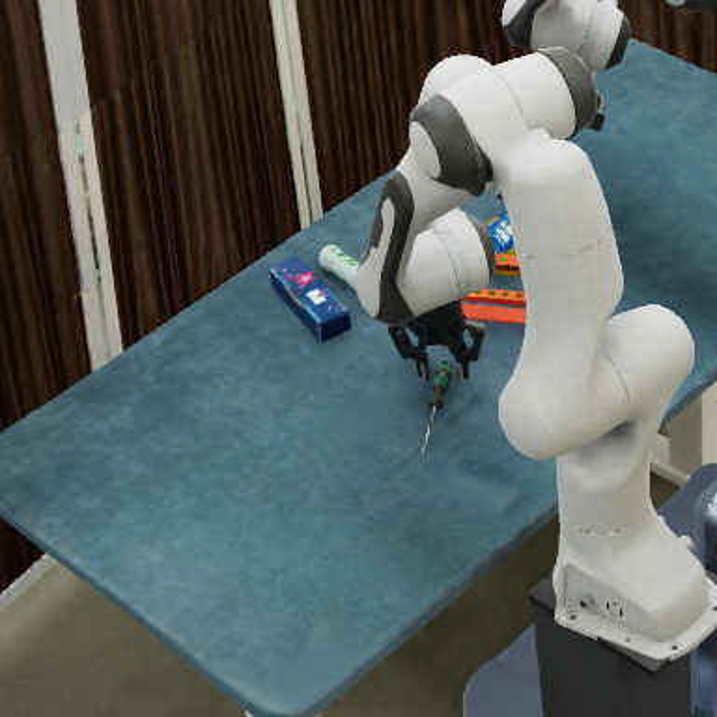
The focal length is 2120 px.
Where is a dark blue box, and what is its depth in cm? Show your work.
Position in the image: (286, 277)
Edges: (295, 312), (326, 286)
Apparent size = √((326 - 295)² + (312 - 286)²) = 40 px
Actual size ≈ 6.0 cm
Depth = focal length · actual size / apparent size = 2120 · 6.0 / 40 = 318.0 cm
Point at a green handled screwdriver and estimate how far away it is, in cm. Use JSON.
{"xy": [443, 368], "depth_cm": 295.9}
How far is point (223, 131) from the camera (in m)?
3.58
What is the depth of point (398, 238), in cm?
255.5
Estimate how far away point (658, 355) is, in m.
2.41
